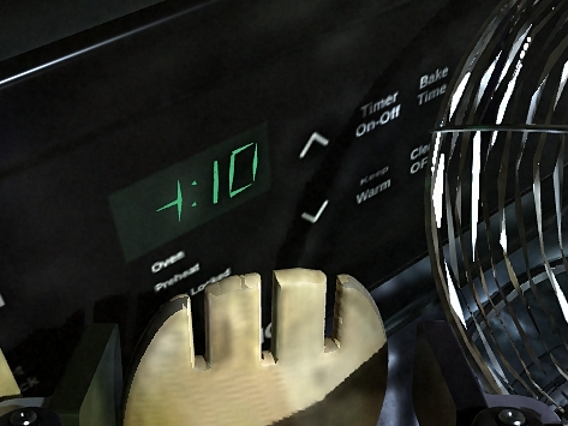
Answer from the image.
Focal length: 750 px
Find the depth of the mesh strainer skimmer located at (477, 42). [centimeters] 19.2
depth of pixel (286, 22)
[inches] 7.2
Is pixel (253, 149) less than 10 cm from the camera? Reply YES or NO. NO
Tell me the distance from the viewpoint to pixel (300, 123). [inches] 8.3
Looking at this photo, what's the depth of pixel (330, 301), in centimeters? 27.1
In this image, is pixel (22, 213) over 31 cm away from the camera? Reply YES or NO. NO
